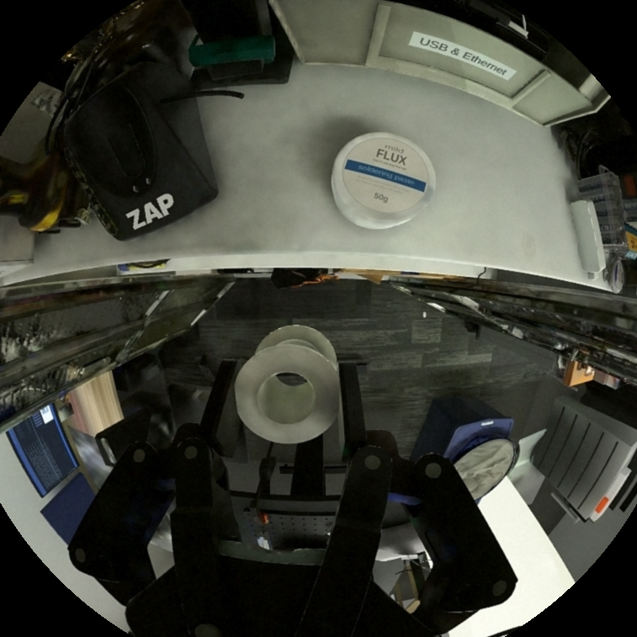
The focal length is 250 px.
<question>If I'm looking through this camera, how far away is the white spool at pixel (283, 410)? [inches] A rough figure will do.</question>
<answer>4 inches</answer>
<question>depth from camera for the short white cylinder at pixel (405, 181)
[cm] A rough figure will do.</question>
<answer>12 centimeters</answer>
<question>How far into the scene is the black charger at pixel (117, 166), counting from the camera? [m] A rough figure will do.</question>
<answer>0.11 meters</answer>
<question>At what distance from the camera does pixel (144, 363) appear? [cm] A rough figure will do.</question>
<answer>133 centimeters</answer>
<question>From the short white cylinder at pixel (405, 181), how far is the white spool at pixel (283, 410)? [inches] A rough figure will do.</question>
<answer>5 inches</answer>
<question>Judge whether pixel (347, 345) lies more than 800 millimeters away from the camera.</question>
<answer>Yes</answer>
